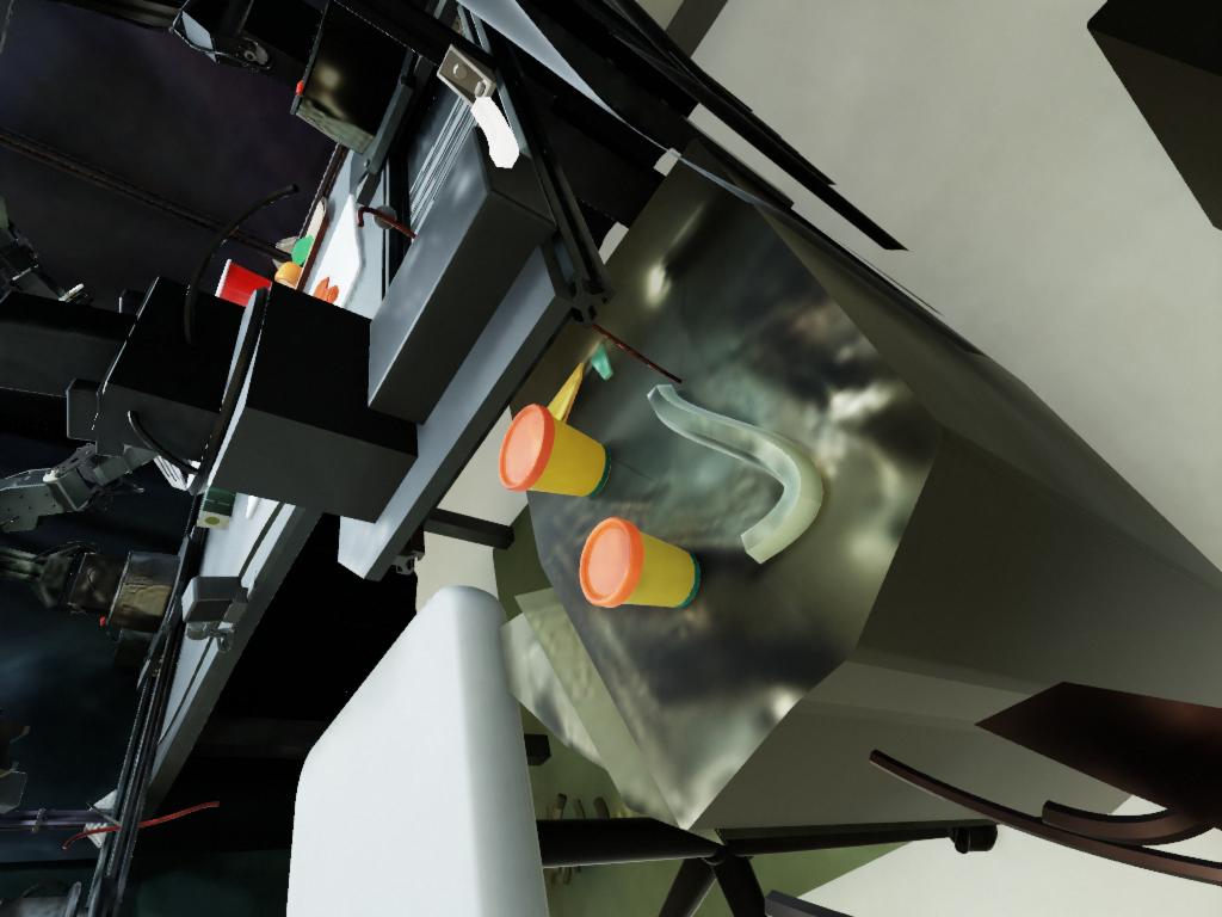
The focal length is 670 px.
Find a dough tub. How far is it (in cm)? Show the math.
Position in the image: (662, 576)
Edges: (579, 562), (698, 562)
Size in pixels = 698 - 579 = 119 px
Real size ≈ 7.2 cm
Distance from the camera = focal length × real size / size in pixels = 670 × 7.2 / 119 = 40.5 cm
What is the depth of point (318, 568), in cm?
155.5
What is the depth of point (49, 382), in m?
0.300
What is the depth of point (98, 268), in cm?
118.4
